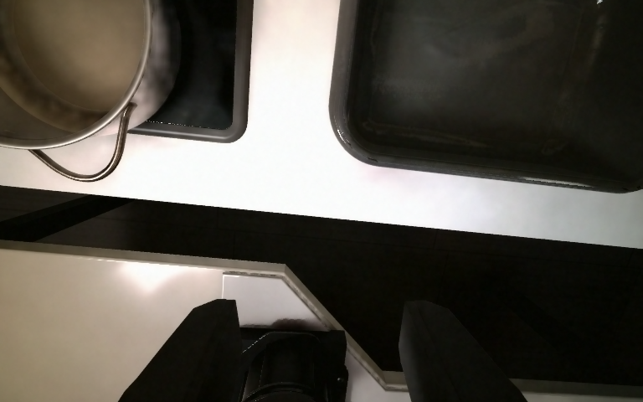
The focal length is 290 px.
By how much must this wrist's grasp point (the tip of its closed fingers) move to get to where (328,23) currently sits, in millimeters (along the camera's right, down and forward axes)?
(5, -147, 82)

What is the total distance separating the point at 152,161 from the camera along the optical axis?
7.49 inches

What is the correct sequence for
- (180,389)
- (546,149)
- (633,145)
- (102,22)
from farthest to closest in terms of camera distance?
1. (546,149)
2. (633,145)
3. (102,22)
4. (180,389)

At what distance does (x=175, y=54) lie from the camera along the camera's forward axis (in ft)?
0.514

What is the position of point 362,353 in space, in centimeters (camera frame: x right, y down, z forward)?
(5.5, 20.5, 39.3)

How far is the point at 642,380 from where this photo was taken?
0.975 m

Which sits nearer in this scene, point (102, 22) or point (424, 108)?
point (102, 22)

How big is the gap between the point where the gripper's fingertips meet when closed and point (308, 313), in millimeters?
279

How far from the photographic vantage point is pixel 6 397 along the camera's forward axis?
369mm

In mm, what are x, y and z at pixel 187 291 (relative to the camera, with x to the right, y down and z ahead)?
(-159, 107, 347)

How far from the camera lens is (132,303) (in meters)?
0.347

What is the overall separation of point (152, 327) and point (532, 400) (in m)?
0.526

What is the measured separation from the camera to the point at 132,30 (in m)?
0.168

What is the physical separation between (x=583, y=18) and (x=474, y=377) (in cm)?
31.2

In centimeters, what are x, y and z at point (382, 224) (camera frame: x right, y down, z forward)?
(16.7, 6.3, 79.8)

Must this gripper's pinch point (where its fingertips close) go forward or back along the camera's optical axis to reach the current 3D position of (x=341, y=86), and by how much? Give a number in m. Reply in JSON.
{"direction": "forward", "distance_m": 0.086}

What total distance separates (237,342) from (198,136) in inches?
5.41

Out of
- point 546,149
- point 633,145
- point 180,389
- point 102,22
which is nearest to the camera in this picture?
point 180,389

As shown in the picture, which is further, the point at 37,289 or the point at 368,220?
the point at 37,289

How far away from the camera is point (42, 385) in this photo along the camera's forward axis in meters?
0.368

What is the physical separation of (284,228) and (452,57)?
24.26 inches

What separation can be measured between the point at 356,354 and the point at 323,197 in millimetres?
274

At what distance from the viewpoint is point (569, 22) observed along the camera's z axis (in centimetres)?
23.8

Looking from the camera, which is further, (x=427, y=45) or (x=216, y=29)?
(x=427, y=45)

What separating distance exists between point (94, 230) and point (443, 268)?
95.8 cm

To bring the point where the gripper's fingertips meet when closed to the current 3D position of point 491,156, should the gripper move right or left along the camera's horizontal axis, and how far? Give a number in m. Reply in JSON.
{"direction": "right", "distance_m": 0.146}

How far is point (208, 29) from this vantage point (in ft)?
0.560
